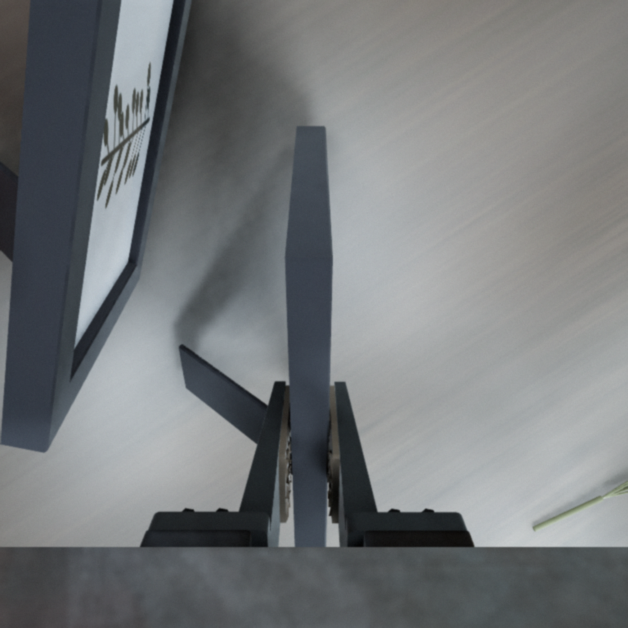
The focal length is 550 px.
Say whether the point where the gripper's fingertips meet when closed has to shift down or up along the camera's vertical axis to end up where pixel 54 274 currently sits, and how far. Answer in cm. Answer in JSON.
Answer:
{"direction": "up", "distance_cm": 4.6}

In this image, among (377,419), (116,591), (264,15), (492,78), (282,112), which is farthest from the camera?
(377,419)

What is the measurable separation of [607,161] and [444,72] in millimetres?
124

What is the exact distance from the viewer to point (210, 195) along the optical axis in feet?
0.791

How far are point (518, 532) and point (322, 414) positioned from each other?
17.41 inches

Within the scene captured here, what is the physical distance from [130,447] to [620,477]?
1.537 ft

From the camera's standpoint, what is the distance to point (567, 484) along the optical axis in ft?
1.661

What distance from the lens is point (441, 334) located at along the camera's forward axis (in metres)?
0.339

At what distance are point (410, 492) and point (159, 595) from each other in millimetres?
348

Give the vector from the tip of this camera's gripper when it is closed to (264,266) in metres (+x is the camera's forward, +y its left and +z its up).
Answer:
(0.064, 0.023, 0.060)

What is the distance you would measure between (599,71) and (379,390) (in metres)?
0.209

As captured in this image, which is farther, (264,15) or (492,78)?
(492,78)

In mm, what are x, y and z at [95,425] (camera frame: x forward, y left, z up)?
(288, 113, -58)

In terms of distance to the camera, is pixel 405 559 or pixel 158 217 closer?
pixel 405 559

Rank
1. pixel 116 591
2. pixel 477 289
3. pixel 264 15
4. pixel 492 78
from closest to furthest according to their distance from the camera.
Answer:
pixel 116 591 < pixel 264 15 < pixel 492 78 < pixel 477 289

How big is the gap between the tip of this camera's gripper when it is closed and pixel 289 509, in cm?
20.4

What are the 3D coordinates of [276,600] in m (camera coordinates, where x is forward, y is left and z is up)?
(0.101, 0.007, -0.052)

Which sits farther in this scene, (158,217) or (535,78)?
(535,78)

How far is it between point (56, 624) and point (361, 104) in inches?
8.49

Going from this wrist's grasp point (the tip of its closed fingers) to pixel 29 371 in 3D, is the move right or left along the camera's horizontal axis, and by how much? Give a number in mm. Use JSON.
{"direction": "left", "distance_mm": 69}

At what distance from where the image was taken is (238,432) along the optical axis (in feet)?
1.069

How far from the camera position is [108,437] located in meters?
0.295

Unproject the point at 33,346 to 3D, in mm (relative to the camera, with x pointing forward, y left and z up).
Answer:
(135, 68, -8)

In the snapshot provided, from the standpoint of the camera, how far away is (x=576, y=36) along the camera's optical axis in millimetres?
260

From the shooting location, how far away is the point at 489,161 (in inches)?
11.08

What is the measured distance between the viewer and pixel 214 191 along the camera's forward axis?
241 mm

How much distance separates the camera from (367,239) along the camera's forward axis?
282 mm
